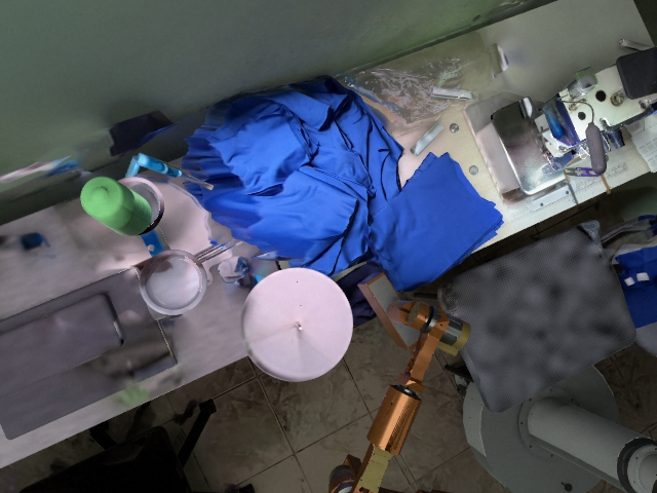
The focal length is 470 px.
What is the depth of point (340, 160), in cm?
114.3
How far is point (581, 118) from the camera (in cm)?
101.1
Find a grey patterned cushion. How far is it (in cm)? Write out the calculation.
Pixel: (554, 319)
Opposite edges: (513, 250), (568, 377)
Apparent size = √((568 − 513)² + (377 − 250)²) = 138 px
Actual size ≈ 42.0 cm
Distance = focal length × actual size / apparent size = 470 × 42.0 / 138 = 143.0 cm
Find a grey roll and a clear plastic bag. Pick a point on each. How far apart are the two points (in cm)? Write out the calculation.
Grey roll: at (418, 150), depth ≈ 119.4 cm
Clear plastic bag: at (409, 104), depth ≈ 121.6 cm
Gap in the image plane ≈ 12.5 cm
Depth gap = 121.6 − 119.4 = 2.2 cm
Total distance = √(gap in the image plane² + depth gap²) = √(12.5² + 2.2²) = 12.7 cm
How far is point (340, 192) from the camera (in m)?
1.09
